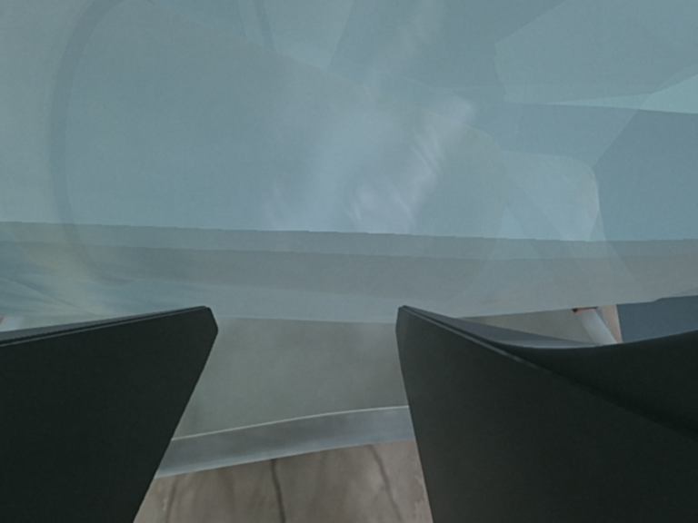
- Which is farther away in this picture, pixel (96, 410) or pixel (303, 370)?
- Pixel (303, 370).
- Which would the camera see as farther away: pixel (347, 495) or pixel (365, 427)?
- Pixel (347, 495).
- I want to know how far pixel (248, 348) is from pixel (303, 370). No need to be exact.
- 5 cm.
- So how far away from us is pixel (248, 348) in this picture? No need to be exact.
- 26 cm.
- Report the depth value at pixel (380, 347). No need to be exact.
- 26 cm.
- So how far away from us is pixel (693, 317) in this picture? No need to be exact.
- 100 cm.
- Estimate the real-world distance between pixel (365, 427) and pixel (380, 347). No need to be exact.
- 15 cm.
